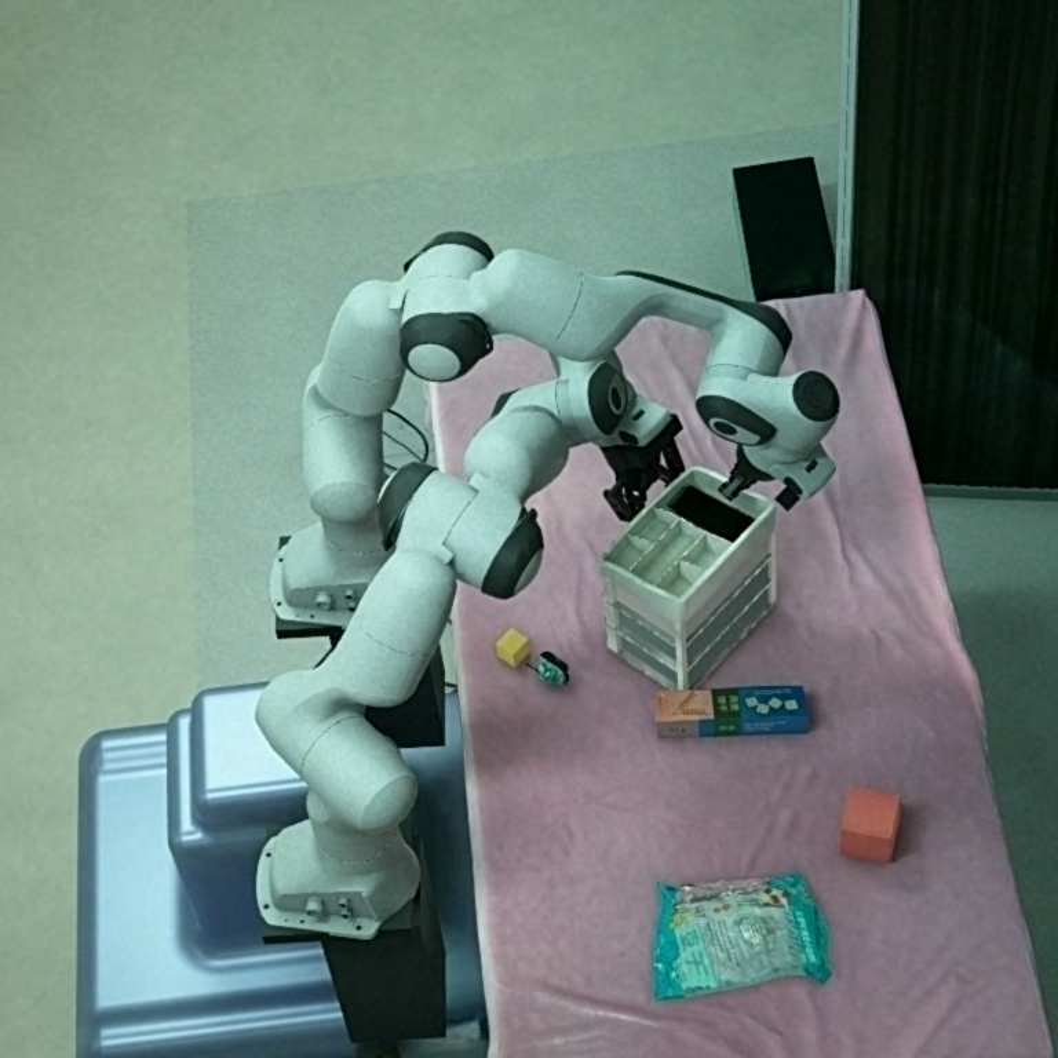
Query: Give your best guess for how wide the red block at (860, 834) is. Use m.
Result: 0.07 meters
